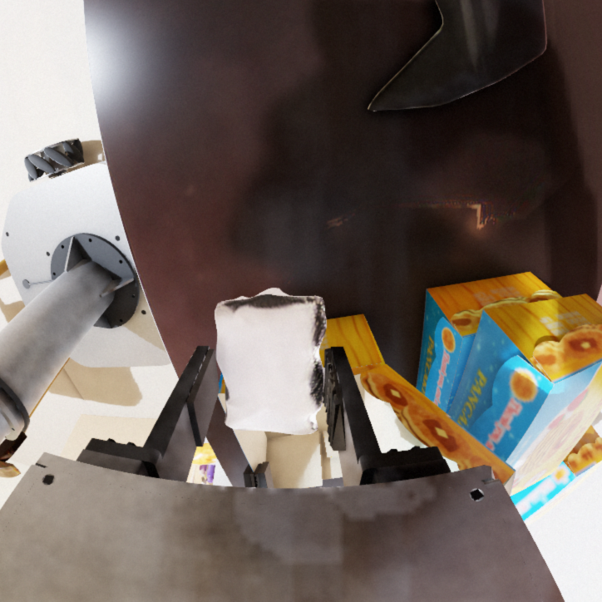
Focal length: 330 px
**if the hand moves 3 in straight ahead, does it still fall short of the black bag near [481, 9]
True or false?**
false

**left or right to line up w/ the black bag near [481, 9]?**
right

